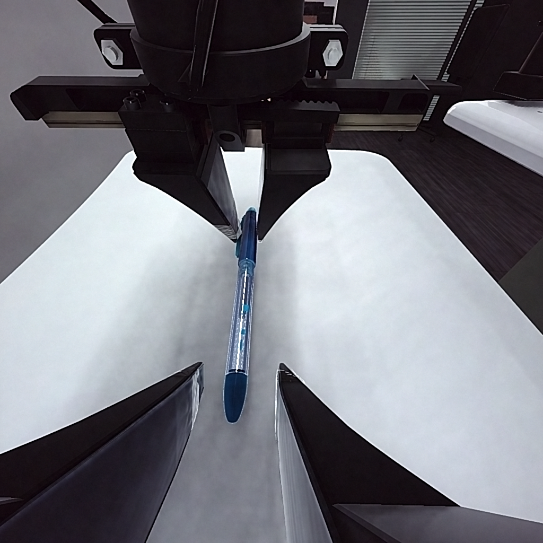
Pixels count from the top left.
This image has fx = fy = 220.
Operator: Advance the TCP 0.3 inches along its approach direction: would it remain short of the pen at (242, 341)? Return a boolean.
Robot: True
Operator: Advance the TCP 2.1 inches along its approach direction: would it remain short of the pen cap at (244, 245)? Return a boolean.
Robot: True
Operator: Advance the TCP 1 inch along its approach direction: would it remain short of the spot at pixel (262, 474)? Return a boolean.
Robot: False
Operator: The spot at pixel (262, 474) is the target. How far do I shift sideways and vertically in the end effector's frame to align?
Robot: Right 0.3 inches and down 2.4 inches
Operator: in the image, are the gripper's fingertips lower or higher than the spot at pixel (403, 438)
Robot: Higher
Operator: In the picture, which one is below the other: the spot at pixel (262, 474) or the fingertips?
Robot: The spot at pixel (262, 474)
